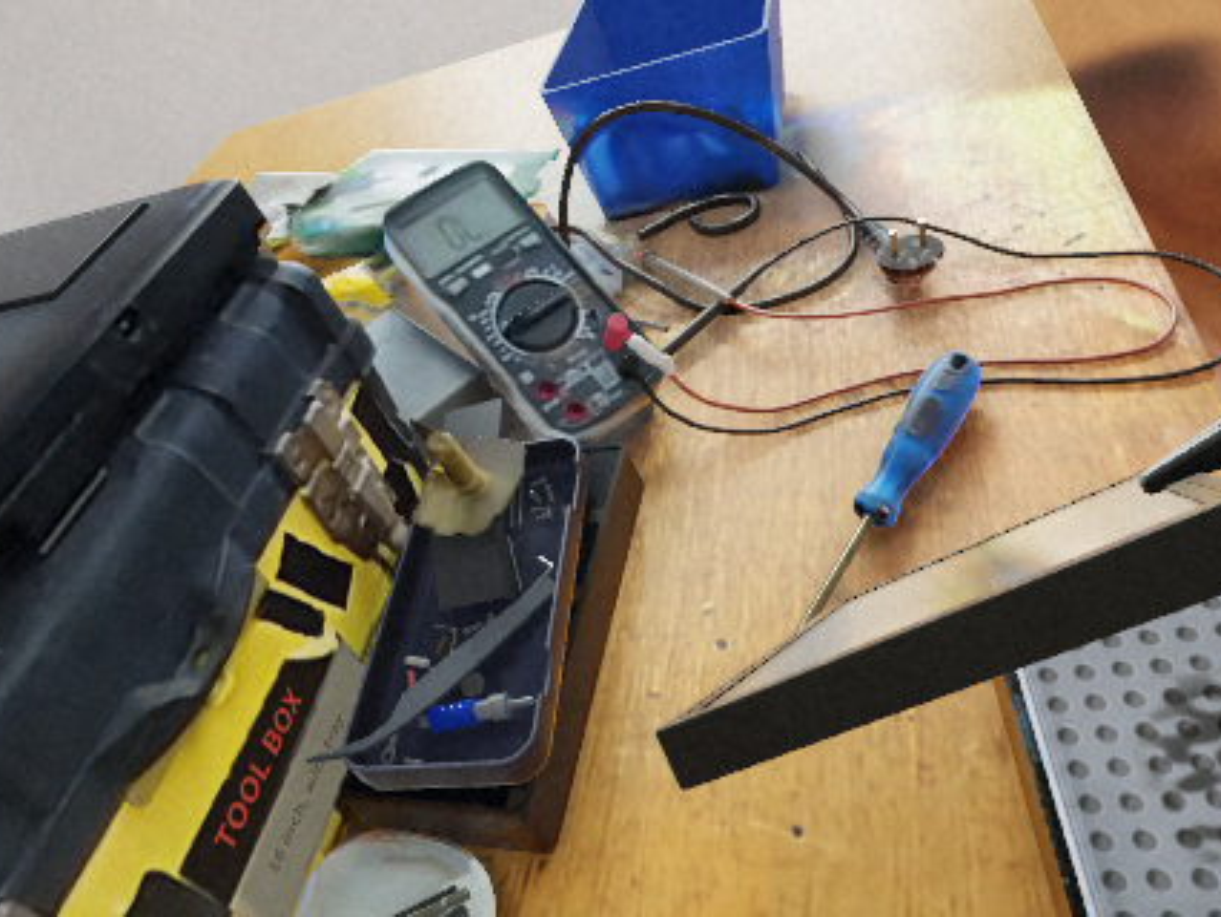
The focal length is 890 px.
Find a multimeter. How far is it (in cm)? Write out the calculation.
Position in the image: (497, 296)
Edge pixels: (465, 349), (577, 258)
Apparent size = √((577 − 465)² + (349 − 258)²) = 144 px
True size ≈ 8.1 cm
Depth = focal length × true size / apparent size = 890 × 8.1 / 144 = 50.1 cm
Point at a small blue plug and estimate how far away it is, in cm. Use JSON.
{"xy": [434, 717], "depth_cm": 35.3}
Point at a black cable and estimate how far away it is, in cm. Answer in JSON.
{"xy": [563, 213], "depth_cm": 62.9}
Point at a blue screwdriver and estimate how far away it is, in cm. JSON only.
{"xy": [932, 419], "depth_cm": 40.0}
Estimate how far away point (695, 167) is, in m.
0.633
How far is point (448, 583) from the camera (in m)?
0.392
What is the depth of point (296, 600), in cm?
35.9
